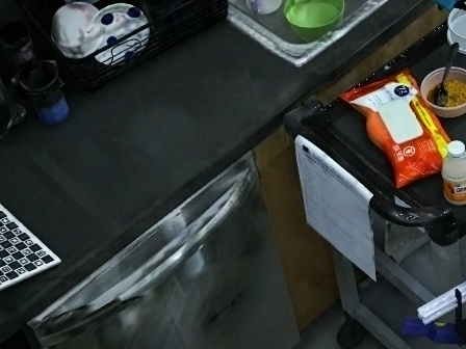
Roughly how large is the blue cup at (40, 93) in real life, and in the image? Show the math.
True span ≈ 13.0 cm
Edge pixels: (40, 60), (40, 120)
Span in the image = 120 - 60 = 60 px
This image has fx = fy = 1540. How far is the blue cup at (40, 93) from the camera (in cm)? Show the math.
Depth = focal length · true span / span in the image = 1540 · 13.0 / 60 = 333.7 cm
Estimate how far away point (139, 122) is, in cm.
320.8
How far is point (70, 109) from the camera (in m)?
3.253
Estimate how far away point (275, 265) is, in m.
3.456
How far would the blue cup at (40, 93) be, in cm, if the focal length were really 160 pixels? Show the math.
Depth = focal length · true span / span in the image = 160 · 13.0 / 60 = 34.7 cm
